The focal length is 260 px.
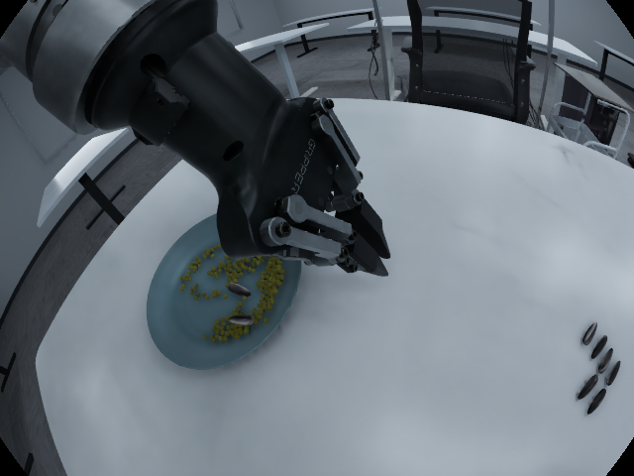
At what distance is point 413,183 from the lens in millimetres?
277

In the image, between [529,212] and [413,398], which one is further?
[529,212]

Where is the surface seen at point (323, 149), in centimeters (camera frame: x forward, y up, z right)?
(12.5, 4.5, 0.3)

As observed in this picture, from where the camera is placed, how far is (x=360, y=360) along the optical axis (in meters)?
0.178

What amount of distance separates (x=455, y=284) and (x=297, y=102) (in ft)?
0.599

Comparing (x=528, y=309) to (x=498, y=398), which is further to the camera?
(x=528, y=309)

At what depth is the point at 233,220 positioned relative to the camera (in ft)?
0.305

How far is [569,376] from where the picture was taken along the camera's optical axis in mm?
112

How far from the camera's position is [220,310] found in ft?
0.752

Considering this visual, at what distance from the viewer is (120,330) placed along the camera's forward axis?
24.8cm

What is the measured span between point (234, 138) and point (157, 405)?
0.841 feet

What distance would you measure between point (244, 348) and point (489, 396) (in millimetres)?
192

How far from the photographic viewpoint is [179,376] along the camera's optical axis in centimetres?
19.8

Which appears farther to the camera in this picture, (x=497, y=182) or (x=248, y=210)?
(x=497, y=182)

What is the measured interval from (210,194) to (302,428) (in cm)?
33.3

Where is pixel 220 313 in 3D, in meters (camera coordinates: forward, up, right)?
(0.227, -0.072, -0.092)

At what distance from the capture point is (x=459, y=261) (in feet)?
0.675
